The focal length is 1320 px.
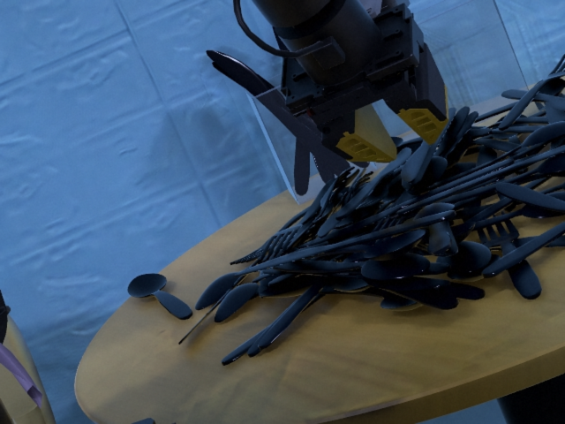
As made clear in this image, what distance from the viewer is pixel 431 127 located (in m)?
0.925

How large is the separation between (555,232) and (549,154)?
10.4cm

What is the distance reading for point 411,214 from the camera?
2.973ft

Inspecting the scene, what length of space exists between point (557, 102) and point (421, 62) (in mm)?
138

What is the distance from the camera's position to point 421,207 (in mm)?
880

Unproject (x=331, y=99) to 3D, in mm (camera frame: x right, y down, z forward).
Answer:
(33, -75, 884)

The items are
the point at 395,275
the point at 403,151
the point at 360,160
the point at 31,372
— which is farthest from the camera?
the point at 31,372

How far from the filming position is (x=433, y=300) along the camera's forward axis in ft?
2.413

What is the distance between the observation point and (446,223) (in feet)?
2.621

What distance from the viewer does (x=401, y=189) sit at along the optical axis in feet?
3.295

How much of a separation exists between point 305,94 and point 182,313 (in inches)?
7.34

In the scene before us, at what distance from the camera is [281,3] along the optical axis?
0.833m

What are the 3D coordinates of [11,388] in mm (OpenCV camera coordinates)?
(-229, 149, 1119)

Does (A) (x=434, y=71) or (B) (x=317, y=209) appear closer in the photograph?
(A) (x=434, y=71)

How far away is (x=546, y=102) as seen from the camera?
101.0cm

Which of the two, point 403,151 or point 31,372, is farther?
point 31,372

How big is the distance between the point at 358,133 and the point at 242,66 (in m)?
0.258
